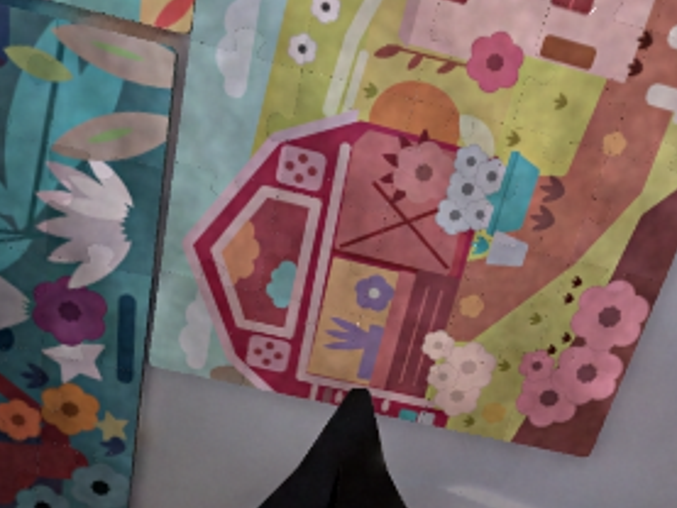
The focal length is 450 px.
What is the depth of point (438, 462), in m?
0.241
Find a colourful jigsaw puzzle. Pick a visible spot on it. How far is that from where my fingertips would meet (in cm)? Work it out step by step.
Where the fingertips would meet: pixel (360, 407), depth ≈ 11.3 cm
Colourful jigsaw puzzle: pixel (441, 267), depth ≈ 21.0 cm
Ahead = object depth - fingertip depth = 21.0 - 11.3 = 9.7 cm
Right of the fingertips ≈ 2.9 cm
Down from the fingertips ≈ -2.8 cm
Distance = √(ahead² + right² + down²) = √(9.7² + 2.9² + (-2.8)²) = 10.5 cm
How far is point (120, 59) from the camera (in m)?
0.185
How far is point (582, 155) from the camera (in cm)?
19.8
